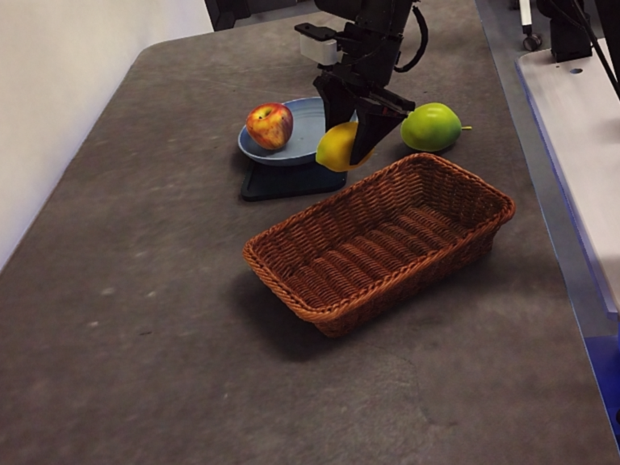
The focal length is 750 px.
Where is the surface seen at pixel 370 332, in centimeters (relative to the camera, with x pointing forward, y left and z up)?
(83.7, -6.7, -11.2)

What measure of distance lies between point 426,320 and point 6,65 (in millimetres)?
822

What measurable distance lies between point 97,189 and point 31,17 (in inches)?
13.42

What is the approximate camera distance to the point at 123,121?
1.467m

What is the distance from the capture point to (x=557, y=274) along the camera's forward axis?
0.849m

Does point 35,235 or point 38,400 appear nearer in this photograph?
point 38,400

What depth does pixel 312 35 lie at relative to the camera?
2.682 feet

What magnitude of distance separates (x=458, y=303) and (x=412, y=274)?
74mm

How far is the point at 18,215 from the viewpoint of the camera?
1184 millimetres

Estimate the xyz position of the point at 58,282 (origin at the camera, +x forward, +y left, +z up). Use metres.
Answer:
(1.051, 0.357, -0.071)

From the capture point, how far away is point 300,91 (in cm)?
140.1

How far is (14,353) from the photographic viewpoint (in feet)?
3.085

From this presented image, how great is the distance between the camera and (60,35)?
4.614 ft

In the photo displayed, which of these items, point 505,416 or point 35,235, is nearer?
point 505,416

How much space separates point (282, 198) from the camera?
3.625ft

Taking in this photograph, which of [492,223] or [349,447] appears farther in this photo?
[492,223]

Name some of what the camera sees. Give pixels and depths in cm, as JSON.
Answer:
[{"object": "brown wicker basket", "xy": [411, 258], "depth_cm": 90.3}, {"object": "yellow lemon", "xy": [333, 158], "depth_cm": 89.3}, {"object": "green fruit", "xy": [437, 132], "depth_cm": 107.7}]

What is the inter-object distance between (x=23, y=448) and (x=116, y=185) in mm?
550
